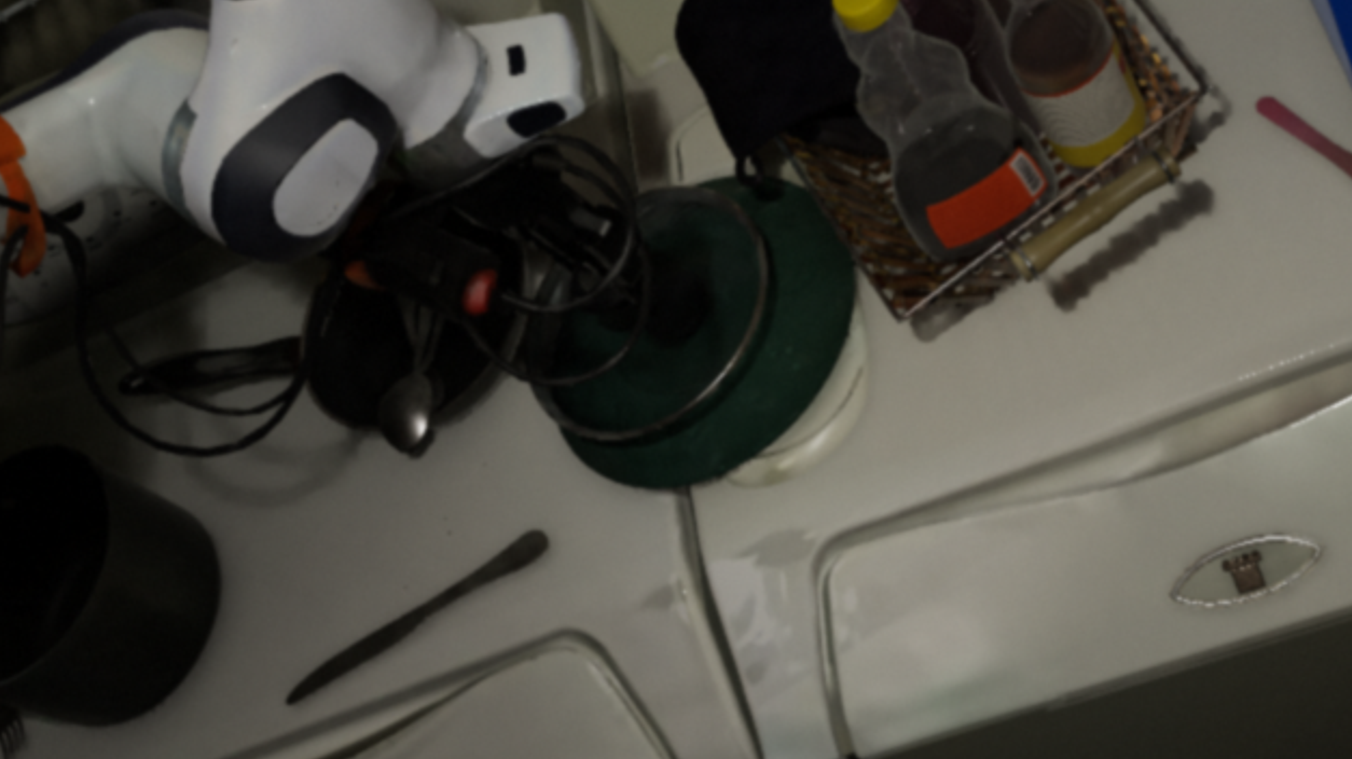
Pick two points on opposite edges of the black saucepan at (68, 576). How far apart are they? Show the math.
Actual size ~ 20.3 cm
Opposite edges: (65, 446), (73, 724)
Size in pixels = sqrt((73 - 65)**2 + (724 - 446)**2) = 278 px
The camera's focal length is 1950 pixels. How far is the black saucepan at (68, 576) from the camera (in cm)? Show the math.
Distance = focal length * actual size / size in pixels = 1950 * 20.3 / 278 = 142.4 cm
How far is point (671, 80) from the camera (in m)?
1.476
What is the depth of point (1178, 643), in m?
1.216
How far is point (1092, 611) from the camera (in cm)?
122.9
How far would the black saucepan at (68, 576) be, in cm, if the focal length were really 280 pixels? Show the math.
Distance = focal length * actual size / size in pixels = 280 * 20.3 / 278 = 20.4 cm
